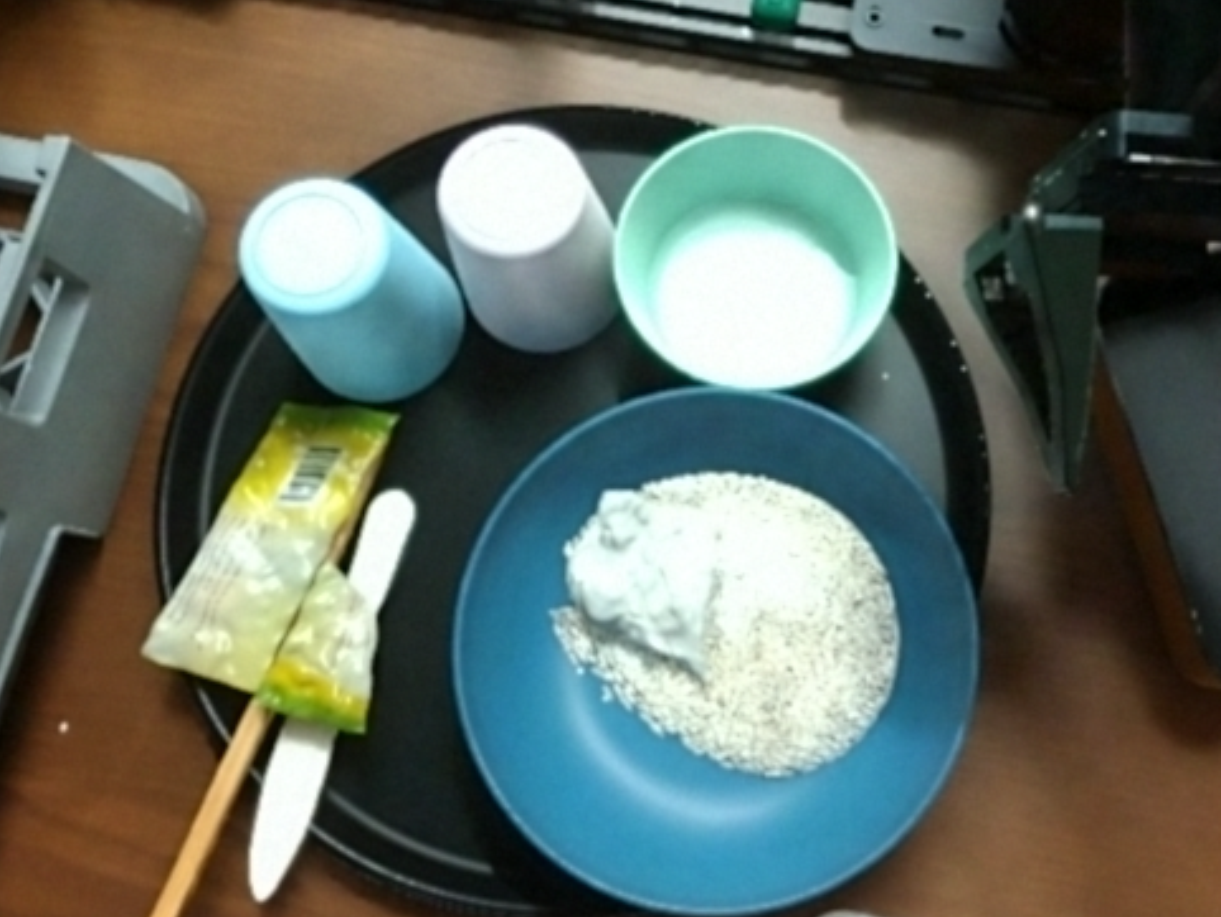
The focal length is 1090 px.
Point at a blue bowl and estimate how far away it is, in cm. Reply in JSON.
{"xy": [682, 844], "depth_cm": 43.6}
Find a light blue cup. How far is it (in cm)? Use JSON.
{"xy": [312, 287], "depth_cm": 41.2}
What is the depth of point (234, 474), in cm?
48.5
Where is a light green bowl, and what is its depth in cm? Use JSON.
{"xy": [776, 284], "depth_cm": 50.6}
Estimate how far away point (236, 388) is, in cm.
49.3
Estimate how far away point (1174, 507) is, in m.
0.489
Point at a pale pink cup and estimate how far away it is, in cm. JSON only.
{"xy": [550, 224], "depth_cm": 42.0}
